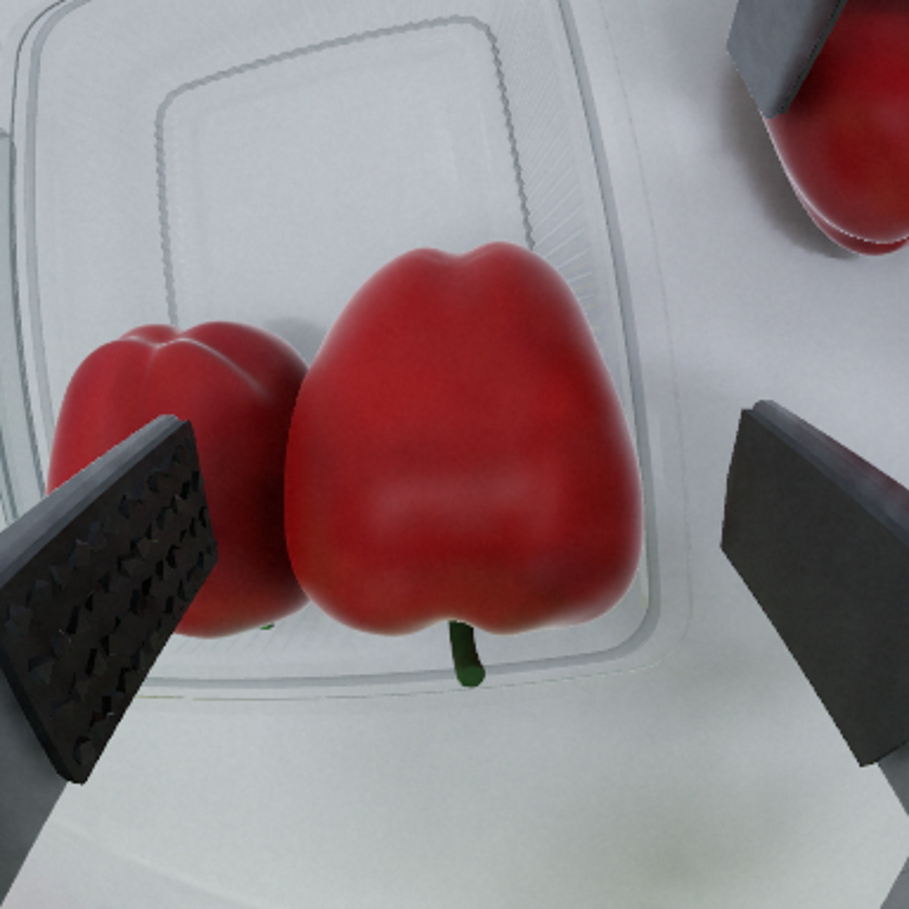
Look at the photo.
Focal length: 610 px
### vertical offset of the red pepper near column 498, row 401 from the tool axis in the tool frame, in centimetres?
0.7 centimeters up

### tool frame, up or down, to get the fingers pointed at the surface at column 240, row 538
down

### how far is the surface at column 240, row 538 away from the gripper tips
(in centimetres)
5.7 centimeters

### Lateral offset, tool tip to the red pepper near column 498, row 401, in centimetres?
0.5 centimeters right

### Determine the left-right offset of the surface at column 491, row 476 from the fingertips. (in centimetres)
0.4 centimeters right

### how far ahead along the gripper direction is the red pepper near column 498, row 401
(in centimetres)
2.0 centimeters

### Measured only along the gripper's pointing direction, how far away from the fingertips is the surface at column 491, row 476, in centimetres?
1.1 centimeters

